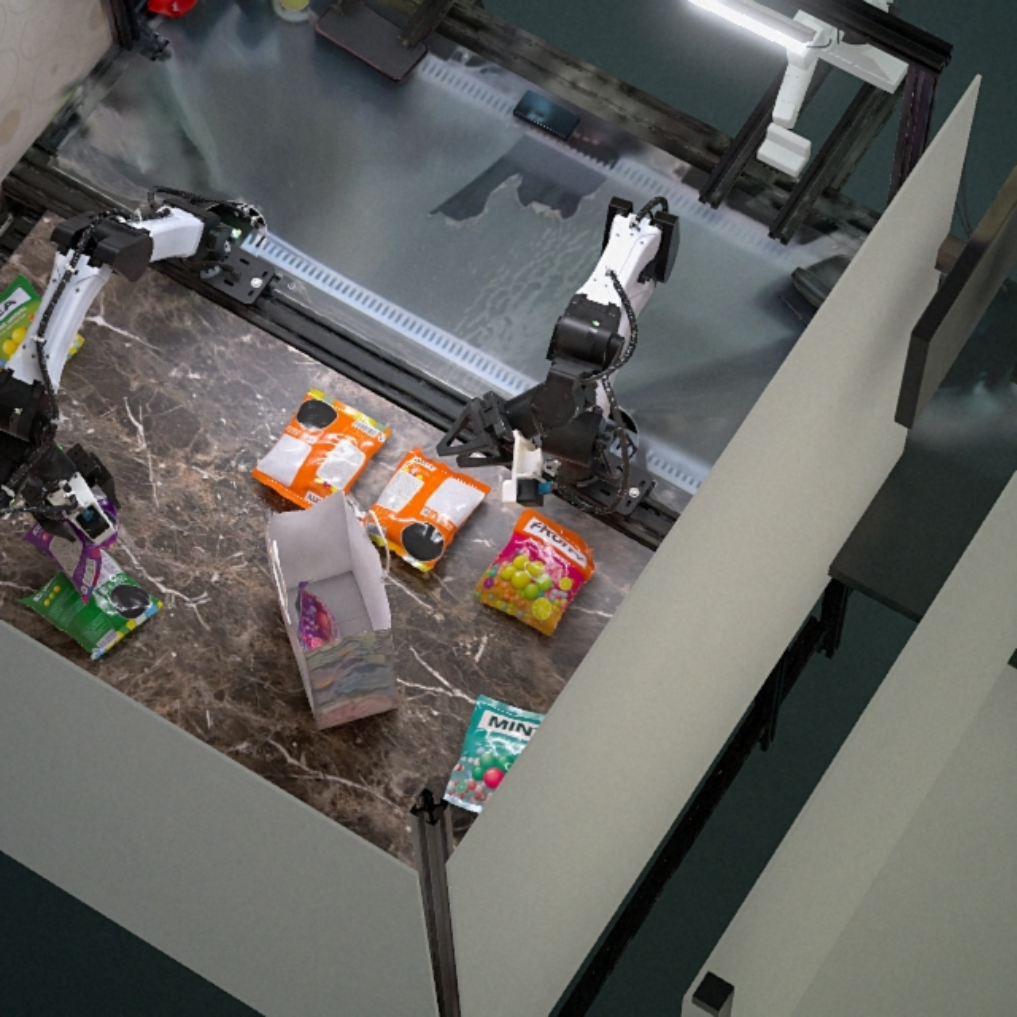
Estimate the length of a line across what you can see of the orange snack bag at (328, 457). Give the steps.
Physical span ≈ 12.3 cm
Endpoints: (284, 427), (357, 477)
Span in pixels = √((357 − 284)² + (477 − 427)²) = 88 px
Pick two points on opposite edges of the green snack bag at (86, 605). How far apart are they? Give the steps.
Physical span ≈ 11.1 cm
Endpoints: (64, 630), (120, 569)
Span in pixels = √((120 − 64)² + (630 − 569)²) = 83 px
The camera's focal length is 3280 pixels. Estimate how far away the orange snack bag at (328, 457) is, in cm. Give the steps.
Distance = focal length × physical span / span in pixels = 3280 × 12.3 / 88 = 458.5 cm
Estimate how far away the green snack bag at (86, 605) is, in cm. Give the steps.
Distance = focal length × physical span / span in pixels = 3280 × 11.1 / 83 = 438.7 cm
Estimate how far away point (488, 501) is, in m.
4.416
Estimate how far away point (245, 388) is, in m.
4.495
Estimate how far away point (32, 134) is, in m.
4.653
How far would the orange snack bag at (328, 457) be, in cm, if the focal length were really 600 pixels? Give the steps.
Distance = focal length × physical span / span in pixels = 600 × 12.3 / 88 = 83.9 cm
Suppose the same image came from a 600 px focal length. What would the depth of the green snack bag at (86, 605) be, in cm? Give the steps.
Distance = focal length × physical span / span in pixels = 600 × 11.1 / 83 = 80.2 cm
